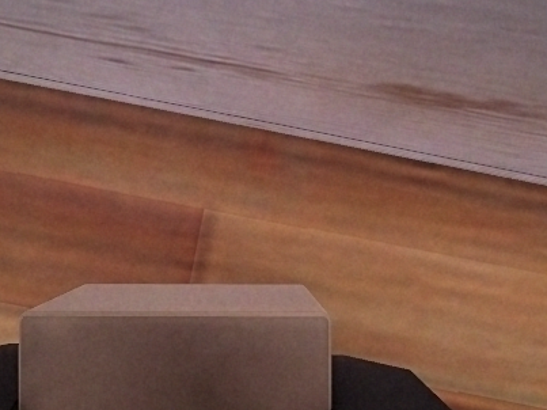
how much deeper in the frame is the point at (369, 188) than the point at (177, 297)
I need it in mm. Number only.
86
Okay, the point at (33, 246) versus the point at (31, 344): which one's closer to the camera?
point at (31, 344)
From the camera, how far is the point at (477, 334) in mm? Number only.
172
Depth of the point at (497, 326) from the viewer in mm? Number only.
172
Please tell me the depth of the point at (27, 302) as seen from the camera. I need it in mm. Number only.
169
